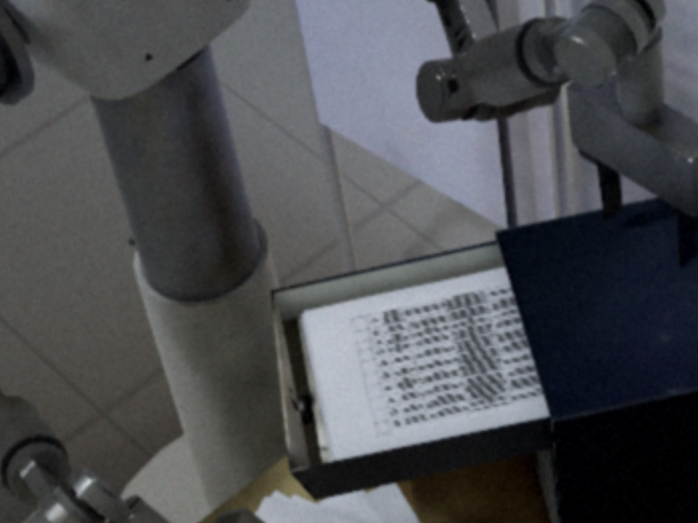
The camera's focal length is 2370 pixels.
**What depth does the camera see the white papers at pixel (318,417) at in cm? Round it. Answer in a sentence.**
I'd estimate 244 centimeters.

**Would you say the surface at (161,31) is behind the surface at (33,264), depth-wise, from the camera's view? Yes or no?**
no

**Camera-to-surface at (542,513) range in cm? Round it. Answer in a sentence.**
The camera is 259 centimeters from the surface at (542,513).

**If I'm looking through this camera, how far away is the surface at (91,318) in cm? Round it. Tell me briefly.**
About 389 centimeters.

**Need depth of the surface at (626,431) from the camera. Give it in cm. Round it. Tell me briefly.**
Maybe 238 centimeters.

